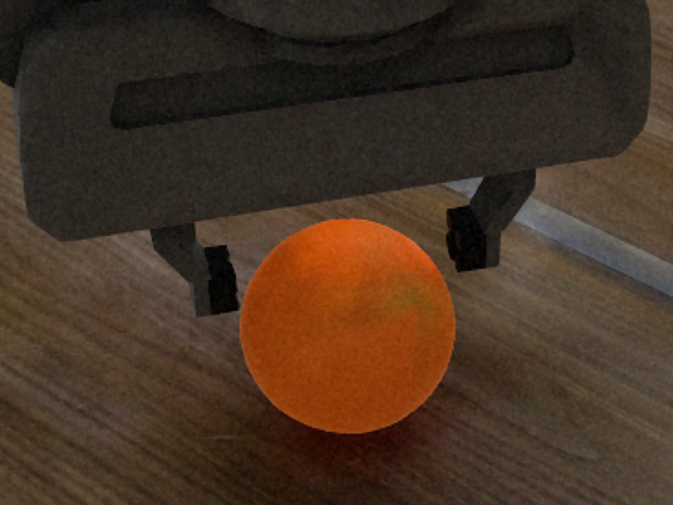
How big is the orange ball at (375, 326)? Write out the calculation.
Actual size ≈ 7.5 cm
Endpoints: (239, 326), (454, 326)
Size in pixels = 454 − 239 = 215 px
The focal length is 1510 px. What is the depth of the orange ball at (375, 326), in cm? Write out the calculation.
Depth = focal length × actual size ÷ size in pixels = 1510 × 7.5 ÷ 215 = 52.7 cm
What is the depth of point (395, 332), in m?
0.512
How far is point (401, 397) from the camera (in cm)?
52.5
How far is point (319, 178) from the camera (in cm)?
47.4
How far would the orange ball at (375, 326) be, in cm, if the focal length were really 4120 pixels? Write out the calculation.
Depth = focal length × actual size ÷ size in pixels = 4120 × 7.5 ÷ 215 = 143.7 cm
